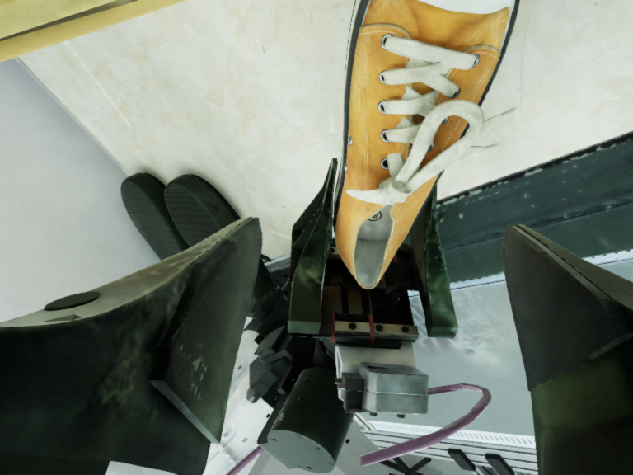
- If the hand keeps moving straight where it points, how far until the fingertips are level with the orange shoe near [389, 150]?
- It's 8.9 cm.
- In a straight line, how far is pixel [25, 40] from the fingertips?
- approx 13.6 cm
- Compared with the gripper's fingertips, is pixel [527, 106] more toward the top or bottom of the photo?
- Pixel [527, 106] is closer to the top edge than the gripper's fingertips.
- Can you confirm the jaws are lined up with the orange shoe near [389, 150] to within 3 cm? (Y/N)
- N
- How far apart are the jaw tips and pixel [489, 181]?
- The gap is 33.8 cm.
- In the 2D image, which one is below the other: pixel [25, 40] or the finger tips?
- The finger tips appear below pixel [25, 40] in the 2D image.
